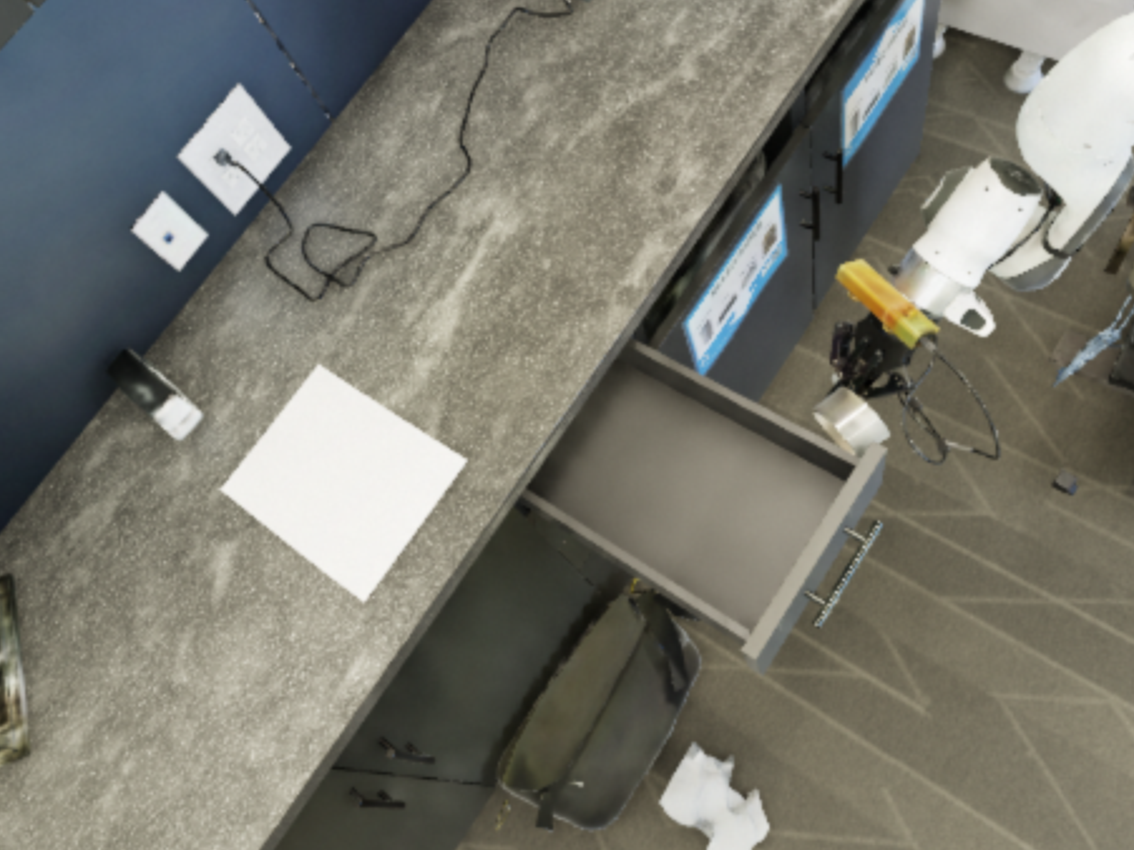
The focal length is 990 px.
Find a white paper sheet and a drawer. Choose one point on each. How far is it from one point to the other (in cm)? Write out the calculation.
White paper sheet: pixel (368, 511), depth ≈ 130.0 cm
Drawer: pixel (627, 466), depth ≈ 140.4 cm
Gap in the image plane ≈ 35.3 cm
Depth gap = 140.4 - 130.0 = 10.4 cm
Straight-line distance = sqrt(gap in the image plane^2 + depth gap^2) = sqrt(35.3^2 + 10.4^2) = 36.8 cm
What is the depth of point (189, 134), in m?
1.383
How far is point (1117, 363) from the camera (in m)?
1.924
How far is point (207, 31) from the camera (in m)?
1.329
